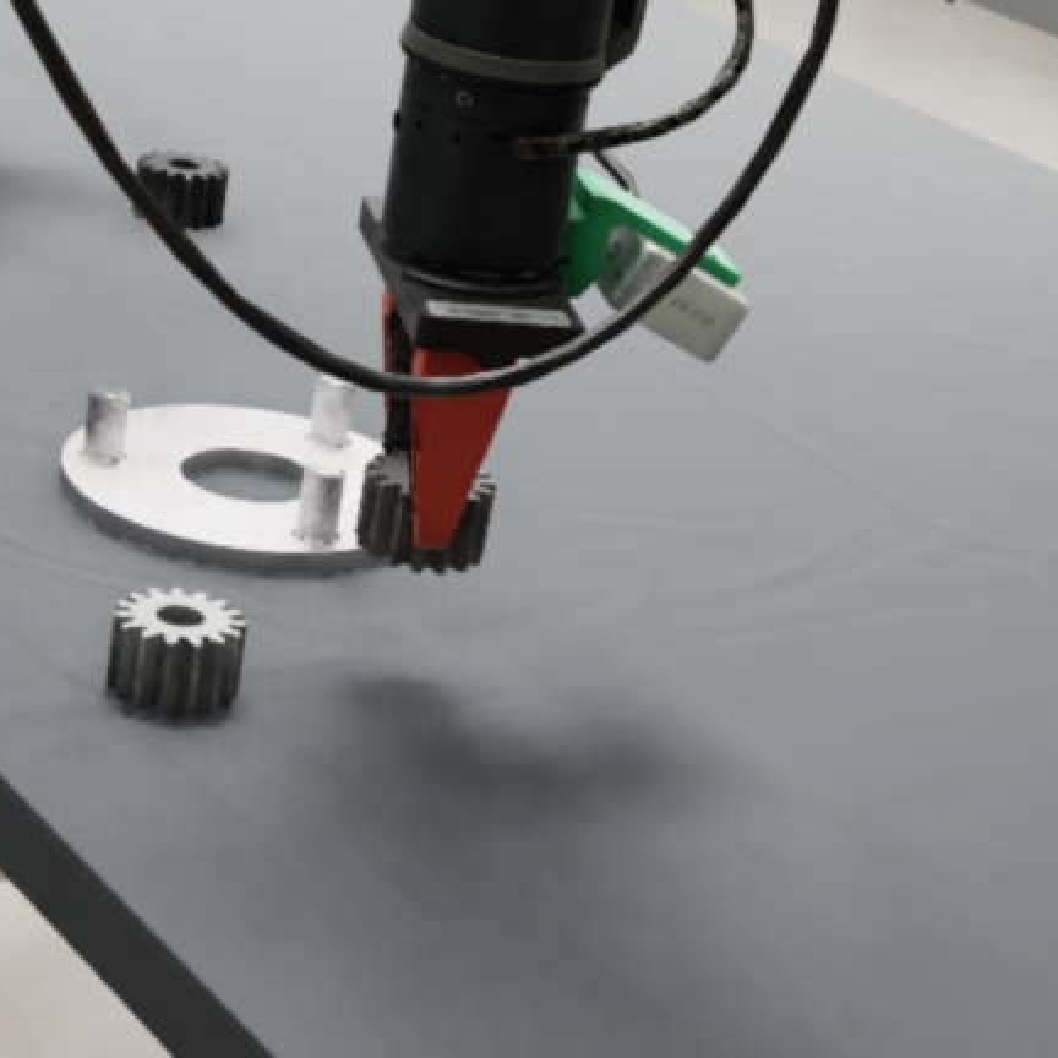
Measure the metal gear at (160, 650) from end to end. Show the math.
True size: about 4.2 cm
Opposite edges: (110, 644), (242, 660)
Size in pixels = sqrt((242 - 110)^2 + (660 - 644)^2) = 133 px
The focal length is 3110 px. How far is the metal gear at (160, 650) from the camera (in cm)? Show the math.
Depth = focal length * true size / size in pixels = 3110 * 4.2 / 133 = 98.2 cm
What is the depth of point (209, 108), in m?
1.621
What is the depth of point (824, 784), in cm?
99.3
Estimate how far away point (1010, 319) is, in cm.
148.6
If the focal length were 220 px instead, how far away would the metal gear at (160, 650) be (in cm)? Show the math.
Depth = focal length * true size / size in pixels = 220 * 4.2 / 133 = 6.9 cm
